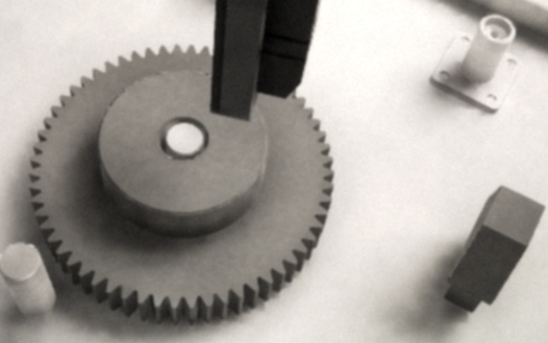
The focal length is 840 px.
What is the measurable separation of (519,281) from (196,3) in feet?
0.331

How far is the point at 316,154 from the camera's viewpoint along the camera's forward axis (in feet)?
0.585

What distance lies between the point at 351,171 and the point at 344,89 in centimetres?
2.2

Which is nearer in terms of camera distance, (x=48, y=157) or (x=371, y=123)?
(x=48, y=157)

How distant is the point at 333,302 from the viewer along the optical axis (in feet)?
0.565

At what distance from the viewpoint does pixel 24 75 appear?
0.194 meters

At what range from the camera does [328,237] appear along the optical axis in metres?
0.180

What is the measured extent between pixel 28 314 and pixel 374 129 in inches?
3.39

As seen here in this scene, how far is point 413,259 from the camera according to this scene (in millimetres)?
179

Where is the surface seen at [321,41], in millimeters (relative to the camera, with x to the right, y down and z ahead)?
(12, -31, 206)

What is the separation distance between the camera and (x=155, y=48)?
0.201 m

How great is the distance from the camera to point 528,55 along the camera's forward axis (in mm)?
209

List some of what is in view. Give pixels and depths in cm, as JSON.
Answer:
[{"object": "gray angular block", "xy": [502, 222], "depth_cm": 15.5}, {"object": "large gray gear", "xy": [252, 225], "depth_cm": 16.9}]

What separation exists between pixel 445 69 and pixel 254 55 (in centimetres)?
9.1

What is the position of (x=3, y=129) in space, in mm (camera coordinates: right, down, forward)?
(-60, -9, 186)

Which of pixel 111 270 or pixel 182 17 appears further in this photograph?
pixel 182 17

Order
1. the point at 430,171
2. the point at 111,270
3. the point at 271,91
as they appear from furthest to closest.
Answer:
the point at 430,171 → the point at 111,270 → the point at 271,91

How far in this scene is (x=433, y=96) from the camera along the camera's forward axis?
20.0 centimetres
